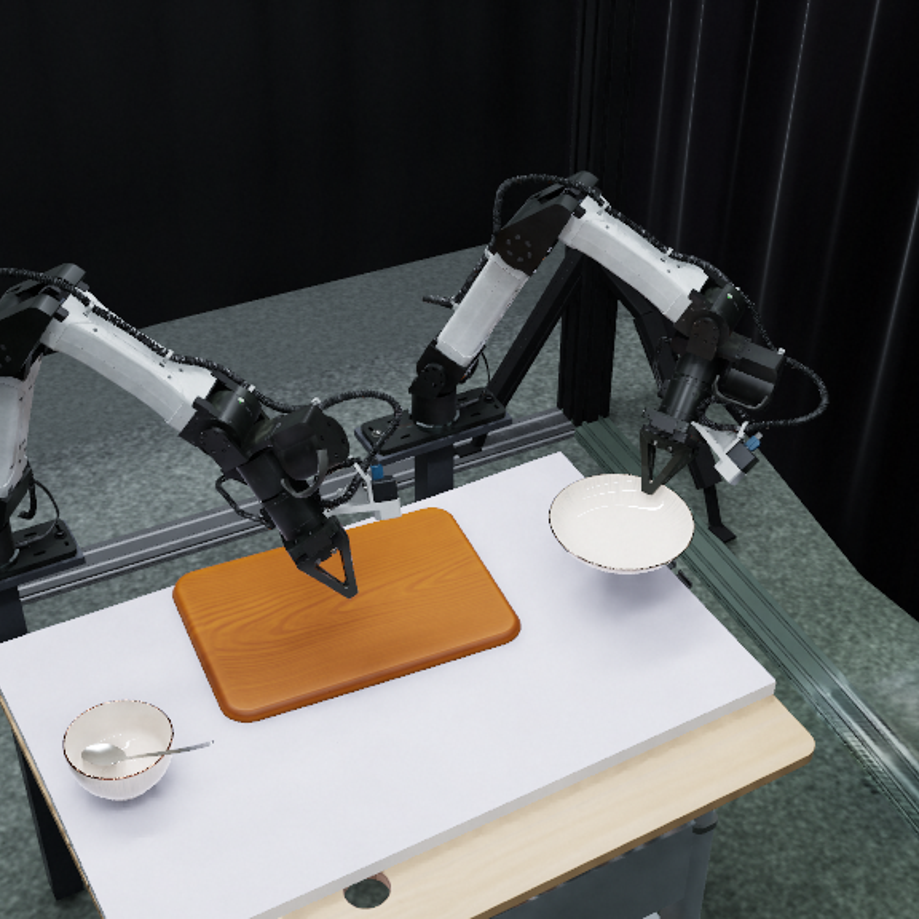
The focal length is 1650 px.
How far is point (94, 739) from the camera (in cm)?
182.4
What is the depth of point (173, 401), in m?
1.804
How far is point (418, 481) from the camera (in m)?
2.389
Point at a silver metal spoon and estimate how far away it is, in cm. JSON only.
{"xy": [118, 755], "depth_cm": 180.5}
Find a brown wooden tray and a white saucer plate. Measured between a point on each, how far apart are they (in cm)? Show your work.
Brown wooden tray: pixel (423, 586), depth: about 205.8 cm
White saucer plate: pixel (595, 519), depth: about 206.3 cm
Offset across the image: about 23.0 cm
Depth offset = 206.3 - 205.8 = 0.5 cm
Straight-line distance = sqrt(offset across the image^2 + depth offset^2) = sqrt(23.0^2 + 0.5^2) = 23.0 cm
